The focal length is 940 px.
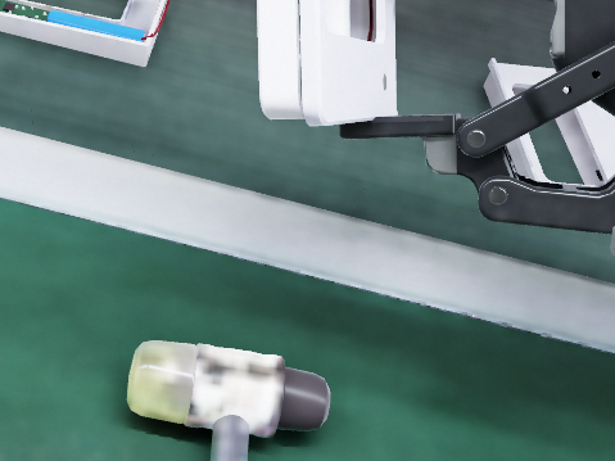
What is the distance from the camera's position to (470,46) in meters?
0.58

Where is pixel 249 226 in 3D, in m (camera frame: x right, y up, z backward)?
(-0.026, 0.002, -0.427)

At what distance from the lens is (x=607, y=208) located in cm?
28.8

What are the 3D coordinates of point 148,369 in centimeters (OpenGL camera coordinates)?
(-5.7, -4.9, -33.5)

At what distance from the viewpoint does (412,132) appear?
301 mm

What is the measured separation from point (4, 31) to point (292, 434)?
0.871ft

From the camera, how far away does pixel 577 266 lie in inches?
18.65

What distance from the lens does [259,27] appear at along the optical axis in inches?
9.71

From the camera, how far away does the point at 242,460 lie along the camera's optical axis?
1.084 feet

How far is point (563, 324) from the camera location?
43.6 centimetres

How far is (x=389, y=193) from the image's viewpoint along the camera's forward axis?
475 mm

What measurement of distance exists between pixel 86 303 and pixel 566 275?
0.23m

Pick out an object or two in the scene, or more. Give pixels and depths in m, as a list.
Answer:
- white housing (28, 22): 0.477 m
- mallet (224, 406): 0.338 m
